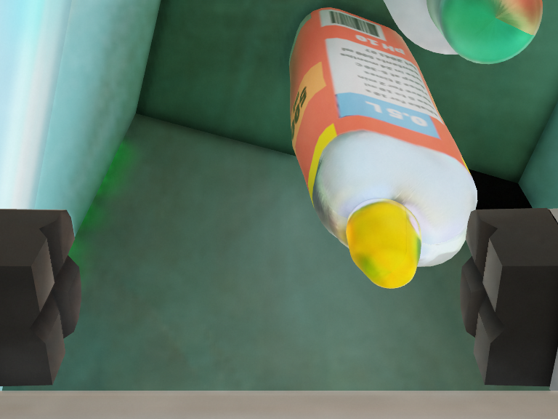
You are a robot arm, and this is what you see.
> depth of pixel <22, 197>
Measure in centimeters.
19.4 centimeters.
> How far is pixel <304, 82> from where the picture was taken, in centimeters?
42.6 centimeters.
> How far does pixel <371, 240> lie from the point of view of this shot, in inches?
12.2 inches.
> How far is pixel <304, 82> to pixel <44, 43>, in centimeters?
26.2 centimeters.
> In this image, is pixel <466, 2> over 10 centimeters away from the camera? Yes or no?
Yes.
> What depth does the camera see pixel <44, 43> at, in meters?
0.174 meters.
